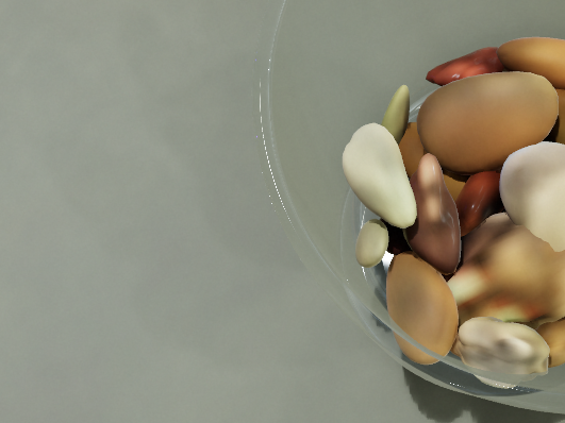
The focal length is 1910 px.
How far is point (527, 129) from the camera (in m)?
0.277
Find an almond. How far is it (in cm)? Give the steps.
Location: (453, 125)
Endpoints: (419, 136), (558, 108)
Size in pixels = √((558 − 419)² + (136 − 108)²) = 142 px
Physical size ≈ 2.1 cm
Depth = focal length × physical size / size in pixels = 1910 × 2.1 / 142 = 28.2 cm
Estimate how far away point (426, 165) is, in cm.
27.5
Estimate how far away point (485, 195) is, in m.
0.278
